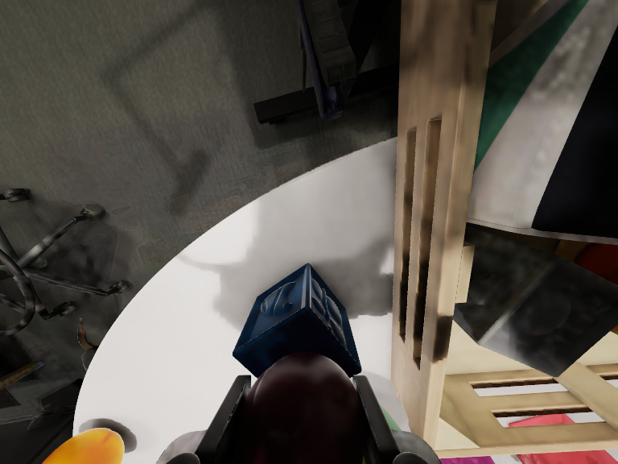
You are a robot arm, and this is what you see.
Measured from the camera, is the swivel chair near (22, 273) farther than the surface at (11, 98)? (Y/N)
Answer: N.
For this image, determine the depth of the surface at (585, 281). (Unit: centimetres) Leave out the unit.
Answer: 8.6
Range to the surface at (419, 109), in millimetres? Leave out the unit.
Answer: 94
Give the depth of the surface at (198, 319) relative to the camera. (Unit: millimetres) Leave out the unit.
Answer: 162
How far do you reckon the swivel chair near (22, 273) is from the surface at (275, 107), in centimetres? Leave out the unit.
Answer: 106.4
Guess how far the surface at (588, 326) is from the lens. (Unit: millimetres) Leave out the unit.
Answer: 95
